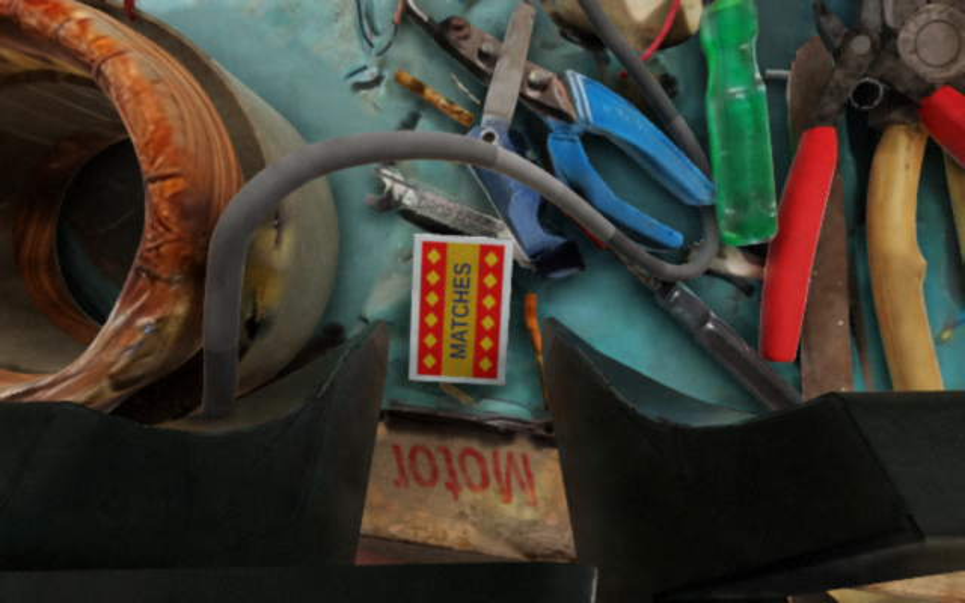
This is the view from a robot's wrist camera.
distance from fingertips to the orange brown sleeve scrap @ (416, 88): 8.3 cm
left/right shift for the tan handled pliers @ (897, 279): 14.8 cm to the right
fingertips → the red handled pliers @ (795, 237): 11.2 cm
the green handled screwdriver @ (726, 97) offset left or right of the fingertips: 8.7 cm to the right
